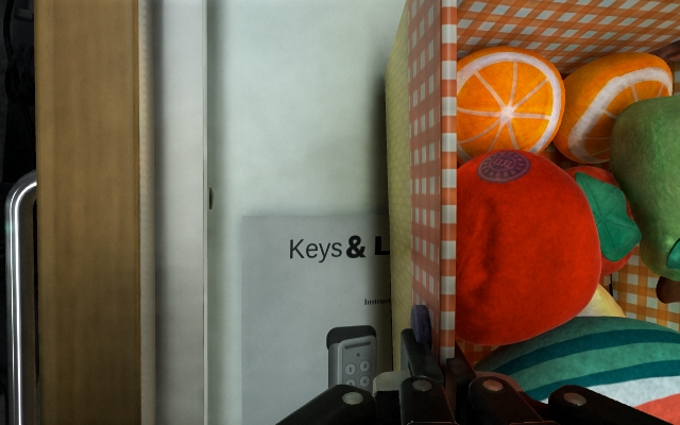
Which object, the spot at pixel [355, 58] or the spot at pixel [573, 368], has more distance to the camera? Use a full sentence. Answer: Out of the spot at pixel [355, 58] and the spot at pixel [573, 368], the one further from the camera is the spot at pixel [355, 58].
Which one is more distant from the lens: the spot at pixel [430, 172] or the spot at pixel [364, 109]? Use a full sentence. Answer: Comparing the spot at pixel [364, 109] and the spot at pixel [430, 172], the more distant object is the spot at pixel [364, 109].
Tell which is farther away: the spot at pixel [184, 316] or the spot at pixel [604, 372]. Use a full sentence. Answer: Ranking the spot at pixel [184, 316] and the spot at pixel [604, 372] by depth, the farther comes out as the spot at pixel [604, 372].
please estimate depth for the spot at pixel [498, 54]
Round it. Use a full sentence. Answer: Measured from the camera, the spot at pixel [498, 54] is 0.20 meters away.
